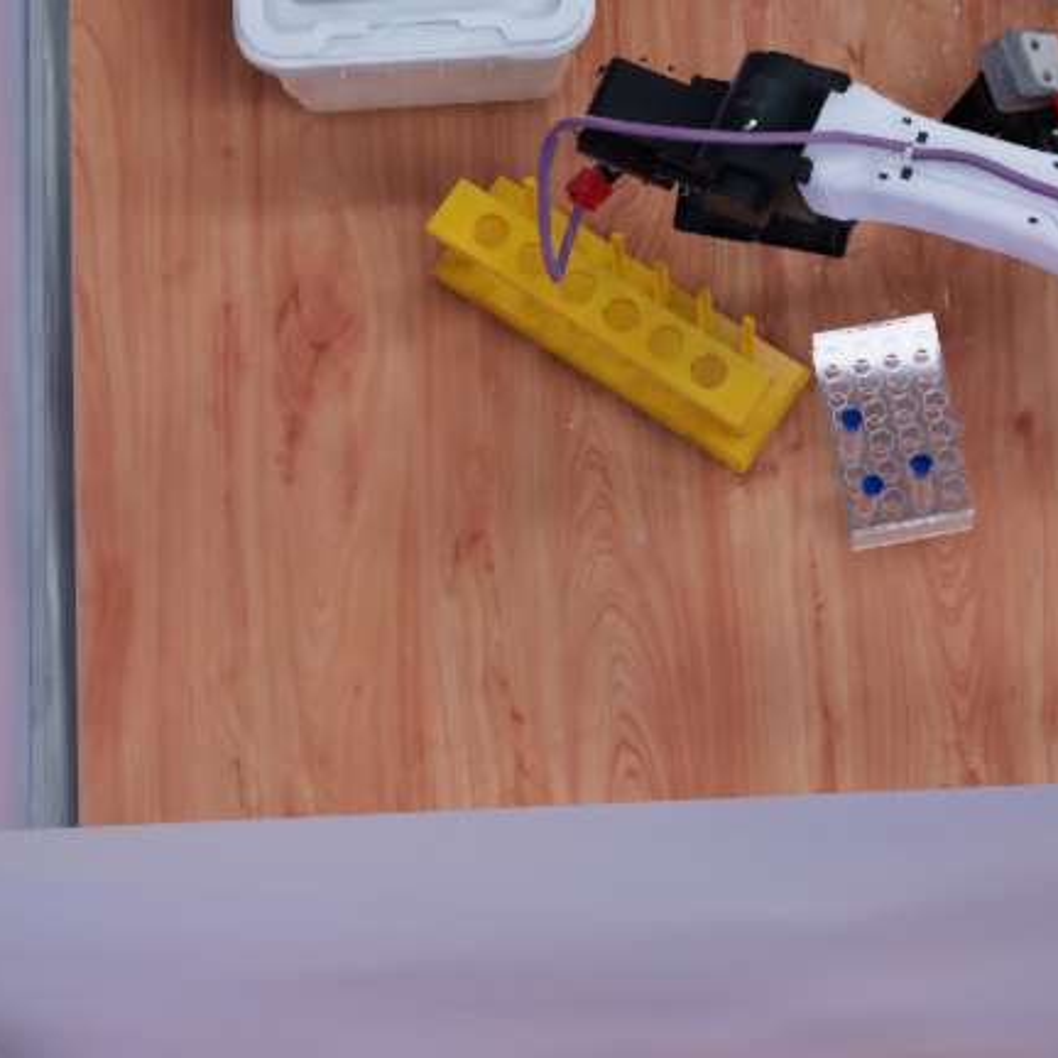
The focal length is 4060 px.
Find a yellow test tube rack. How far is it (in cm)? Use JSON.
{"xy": [625, 329], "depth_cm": 253.3}
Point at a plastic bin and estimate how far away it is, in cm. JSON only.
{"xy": [437, 82], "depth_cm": 251.8}
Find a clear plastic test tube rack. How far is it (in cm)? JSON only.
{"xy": [919, 336], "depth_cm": 253.0}
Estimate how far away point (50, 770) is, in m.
2.519
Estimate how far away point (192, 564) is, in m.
2.522
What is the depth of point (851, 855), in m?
1.677
